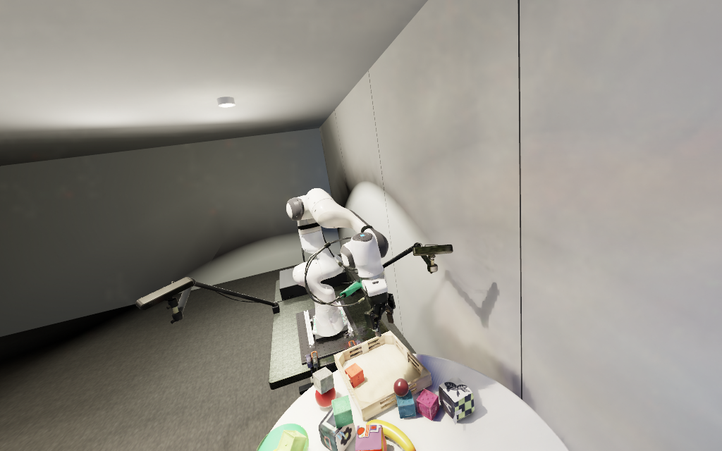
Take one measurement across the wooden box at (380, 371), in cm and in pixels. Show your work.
Physical span ≈ 28.4 cm
Opposite edges: (347, 388), (413, 355)
Span in the image = √((413 - 347)² + (388 - 355)²) = 74 px
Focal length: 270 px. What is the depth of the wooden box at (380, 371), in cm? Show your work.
Distance from the camera = focal length · physical span / span in the image = 270 · 28.4 / 74 = 103.6 cm
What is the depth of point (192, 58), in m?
1.568
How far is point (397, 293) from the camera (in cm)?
277.9
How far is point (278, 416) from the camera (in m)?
2.163
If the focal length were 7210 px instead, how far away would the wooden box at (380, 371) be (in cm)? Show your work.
Distance from the camera = focal length · physical span / span in the image = 7210 · 28.4 / 74 = 2767.1 cm
